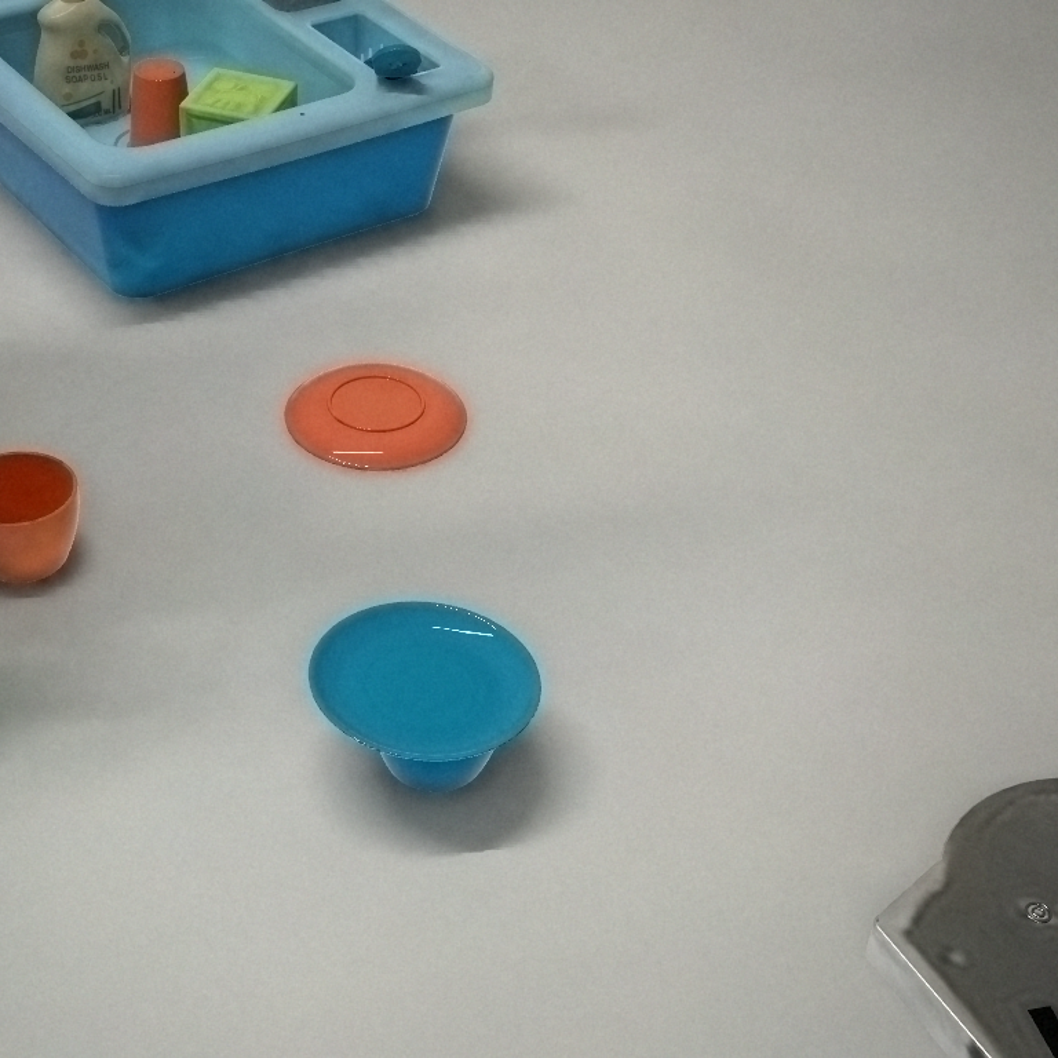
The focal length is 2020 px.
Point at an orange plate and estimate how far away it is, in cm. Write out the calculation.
Pixel: (369, 415)
Opposite edges: (284, 416), (466, 416)
Size in the image = 466 - 284 = 182 px
True size ≈ 9.8 cm
Distance = focal length * true size / size in the image = 2020 * 9.8 / 182 = 108.8 cm
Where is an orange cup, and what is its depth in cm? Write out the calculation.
Pixel: (13, 515)
Opposite edges: (4, 453), (4, 581)
Size in the image = 581 - 453 = 128 px
True size ≈ 6.4 cm
Distance = focal length * true size / size in the image = 2020 * 6.4 / 128 = 101.0 cm
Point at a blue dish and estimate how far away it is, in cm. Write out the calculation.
Pixel: (470, 701)
Opposite edges: (308, 680), (541, 680)
Size in the image = 541 - 308 = 233 px
True size ≈ 9.9 cm
Distance = focal length * true size / size in the image = 2020 * 9.9 / 233 = 85.8 cm
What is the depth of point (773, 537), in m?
1.017
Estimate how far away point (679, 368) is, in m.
1.134
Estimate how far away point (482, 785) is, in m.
0.875
